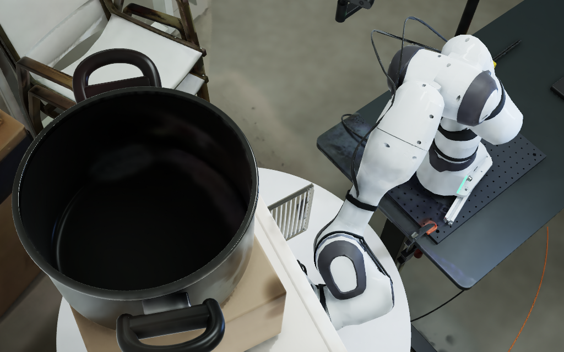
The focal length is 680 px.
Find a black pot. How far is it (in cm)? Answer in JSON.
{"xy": [132, 215], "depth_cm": 82.2}
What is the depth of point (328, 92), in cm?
308.0
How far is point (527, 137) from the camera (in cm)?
203.1
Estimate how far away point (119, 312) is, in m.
0.68
